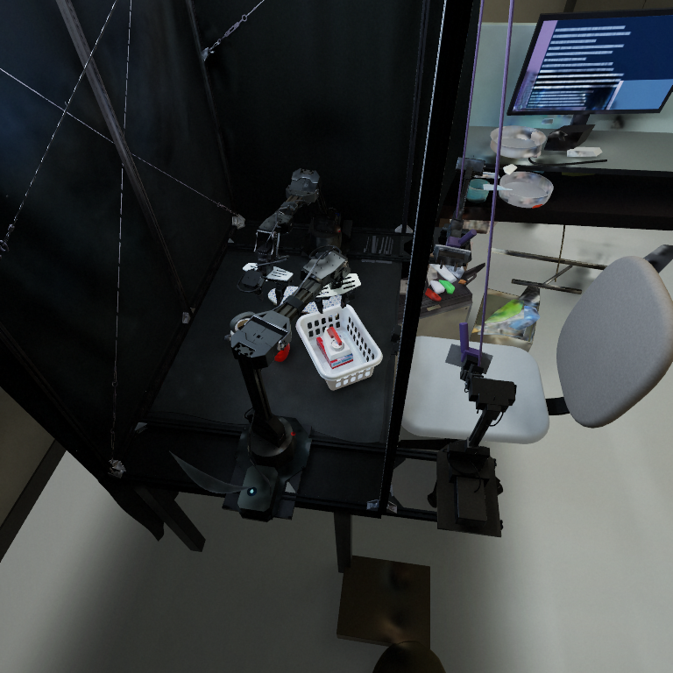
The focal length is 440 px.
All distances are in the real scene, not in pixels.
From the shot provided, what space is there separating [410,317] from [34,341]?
2.626ft

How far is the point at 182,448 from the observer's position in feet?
4.148

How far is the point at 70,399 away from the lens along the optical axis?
1.037 m

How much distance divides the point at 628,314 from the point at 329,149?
1.232 m

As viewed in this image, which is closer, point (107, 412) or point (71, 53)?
point (71, 53)

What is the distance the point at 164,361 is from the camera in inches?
58.10

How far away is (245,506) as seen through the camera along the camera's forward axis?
1.083 m

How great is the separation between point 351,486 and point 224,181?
4.408ft

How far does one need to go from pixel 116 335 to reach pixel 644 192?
7.711ft

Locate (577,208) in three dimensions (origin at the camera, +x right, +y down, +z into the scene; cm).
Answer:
(110.7, -58.5, 201.0)

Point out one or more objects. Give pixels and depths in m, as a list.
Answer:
- toy iron (337, 349): 1.409 m
- round bowl (515, 138): 2.006 m
- white basket (362, 368): 1.303 m

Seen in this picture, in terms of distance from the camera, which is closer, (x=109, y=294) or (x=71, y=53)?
(x=71, y=53)

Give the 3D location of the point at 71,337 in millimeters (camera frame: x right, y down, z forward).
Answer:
(-617, 3, 1021)

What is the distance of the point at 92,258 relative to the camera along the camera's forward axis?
3.507 feet

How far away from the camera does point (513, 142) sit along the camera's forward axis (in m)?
2.000

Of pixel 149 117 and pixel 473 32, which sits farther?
pixel 473 32

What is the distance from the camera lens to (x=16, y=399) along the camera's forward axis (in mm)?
882

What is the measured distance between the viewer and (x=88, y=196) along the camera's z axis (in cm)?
103.5
